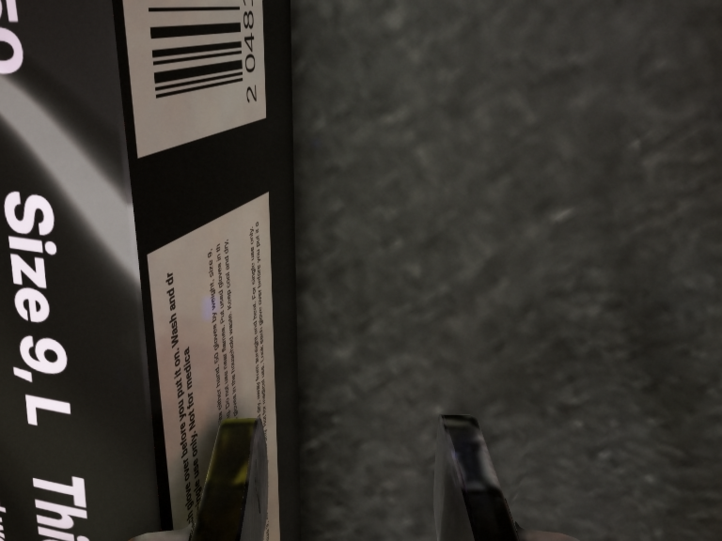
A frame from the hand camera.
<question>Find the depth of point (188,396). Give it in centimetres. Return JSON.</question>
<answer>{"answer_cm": 12.0}</answer>
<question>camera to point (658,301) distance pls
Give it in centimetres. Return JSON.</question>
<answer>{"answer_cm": 13.4}</answer>
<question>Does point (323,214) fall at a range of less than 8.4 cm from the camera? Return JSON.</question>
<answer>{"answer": false}</answer>
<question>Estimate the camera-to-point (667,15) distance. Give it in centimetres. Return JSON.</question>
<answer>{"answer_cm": 12.0}</answer>
